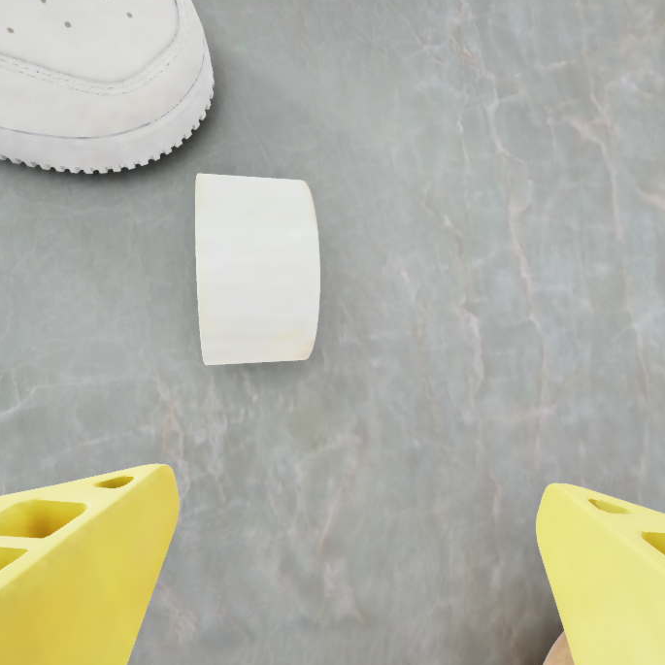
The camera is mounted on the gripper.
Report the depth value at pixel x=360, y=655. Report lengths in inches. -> 7.5 in
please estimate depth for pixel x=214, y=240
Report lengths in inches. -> 4.7 in
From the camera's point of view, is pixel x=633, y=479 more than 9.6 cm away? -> yep
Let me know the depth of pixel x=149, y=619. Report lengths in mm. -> 170 mm
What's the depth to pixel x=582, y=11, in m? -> 0.246 m
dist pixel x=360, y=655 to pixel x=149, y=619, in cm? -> 9.1 cm
